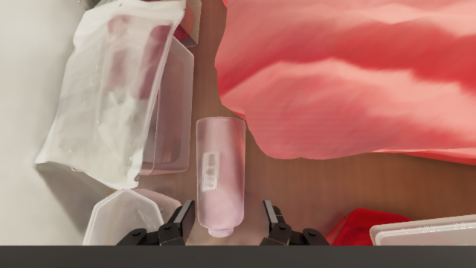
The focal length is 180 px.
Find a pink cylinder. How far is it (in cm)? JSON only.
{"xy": [222, 198], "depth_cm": 17.2}
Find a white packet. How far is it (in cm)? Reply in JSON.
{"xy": [117, 120], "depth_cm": 16.6}
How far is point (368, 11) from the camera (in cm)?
9.8
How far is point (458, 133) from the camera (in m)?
0.099
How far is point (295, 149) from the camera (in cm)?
13.6
